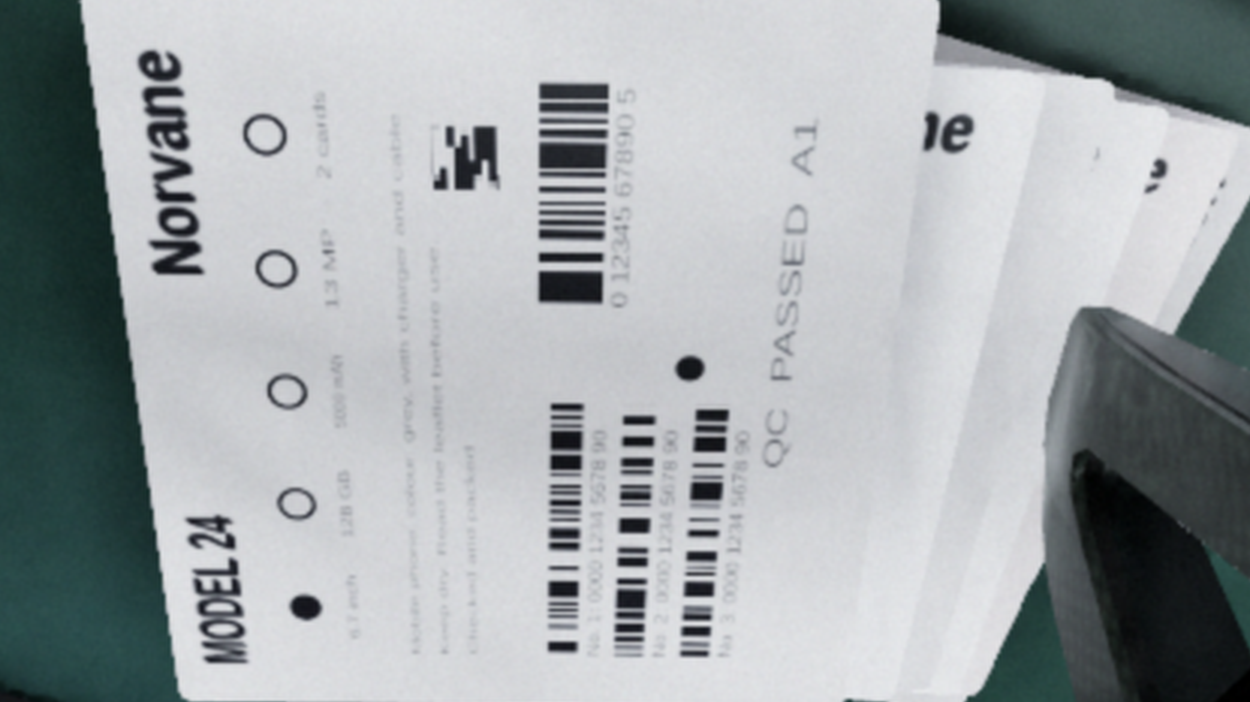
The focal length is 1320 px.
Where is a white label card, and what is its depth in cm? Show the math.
Position in the image: (628, 420)
Endpoints: (129, 343), (891, 350)
Size in pixels = sqrt((891 - 129)^2 + (350 - 343)^2) = 762 px
Actual size ≈ 7.2 cm
Depth = focal length * actual size / size in pixels = 1320 * 7.2 / 762 = 12.5 cm
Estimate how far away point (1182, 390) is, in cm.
8.7
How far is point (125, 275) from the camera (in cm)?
12.1
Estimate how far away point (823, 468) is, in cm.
13.0
